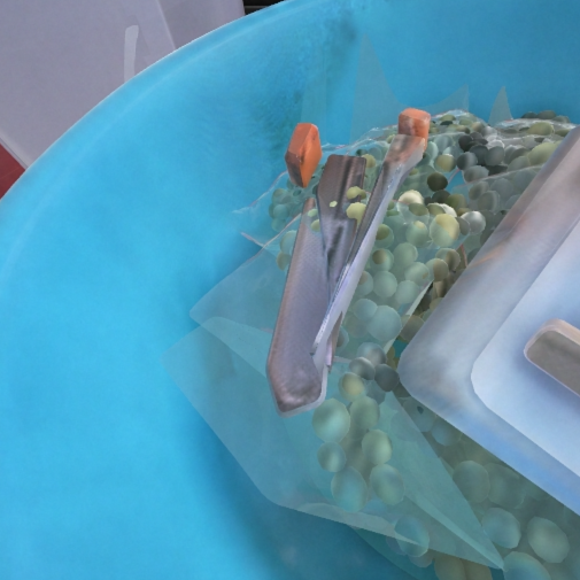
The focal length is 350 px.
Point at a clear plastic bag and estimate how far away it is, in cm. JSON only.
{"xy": [395, 471], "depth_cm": 6.1}
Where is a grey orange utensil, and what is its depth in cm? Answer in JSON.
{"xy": [295, 352], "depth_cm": 7.6}
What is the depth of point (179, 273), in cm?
12.2
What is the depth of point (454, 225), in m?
0.092
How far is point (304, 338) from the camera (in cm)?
7.8
